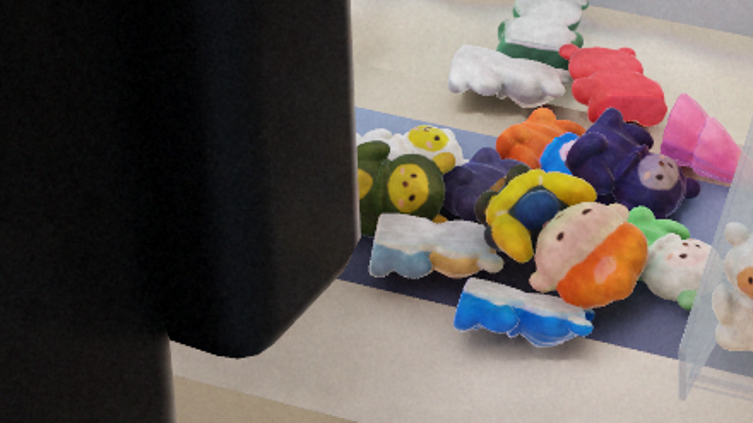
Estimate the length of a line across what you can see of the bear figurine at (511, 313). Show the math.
Actual span ≈ 5.3 cm
Edge pixels: (458, 302), (591, 330)
Span in the image = √((591 - 458)² + (330 - 302)²) = 136 px
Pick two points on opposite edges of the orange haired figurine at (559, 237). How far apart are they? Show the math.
Actual span ≈ 4.8 cm
Edge pixels: (530, 282), (592, 188)
Span in the image = √((592 - 530)² + (282 - 188)²) = 113 px
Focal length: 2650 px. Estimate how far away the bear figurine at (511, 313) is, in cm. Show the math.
Distance from the camera = focal length · actual span / span in the image = 2650 · 5.3 / 136 = 103.3 cm
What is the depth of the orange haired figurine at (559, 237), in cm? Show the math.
Distance from the camera = focal length · actual span / span in the image = 2650 · 4.8 / 113 = 112.6 cm
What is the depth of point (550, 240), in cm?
106.0
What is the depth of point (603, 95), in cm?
117.6
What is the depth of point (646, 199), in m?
1.119
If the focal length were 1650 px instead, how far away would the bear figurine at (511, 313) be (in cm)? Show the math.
Distance from the camera = focal length · actual span / span in the image = 1650 · 5.3 / 136 = 64.3 cm
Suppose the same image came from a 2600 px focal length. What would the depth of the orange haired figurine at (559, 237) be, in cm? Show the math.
Distance from the camera = focal length · actual span / span in the image = 2600 · 4.8 / 113 = 110.4 cm
